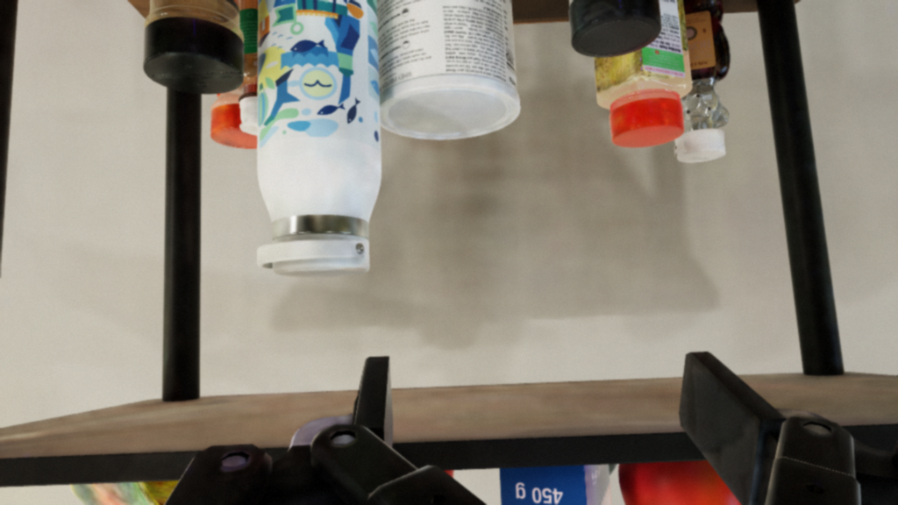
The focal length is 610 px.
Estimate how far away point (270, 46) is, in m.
0.367
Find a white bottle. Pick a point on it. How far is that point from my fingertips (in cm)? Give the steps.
Where the fingertips would meet: at (531, 375), depth ≈ 16.9 cm
White bottle: at (317, 107), depth ≈ 35.3 cm
Ahead = object depth - fingertip depth = 35.3 - 16.9 = 18.4 cm
Right of the fingertips ≈ -10.0 cm
Down from the fingertips ≈ -11.9 cm
Straight-line distance = sqrt(ahead^2 + right^2 + down^2) = sqrt(18.4^2 + (-10.0)^2 + (-11.9)^2) = 24.1 cm
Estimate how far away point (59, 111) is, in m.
0.684
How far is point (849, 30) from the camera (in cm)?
68.7
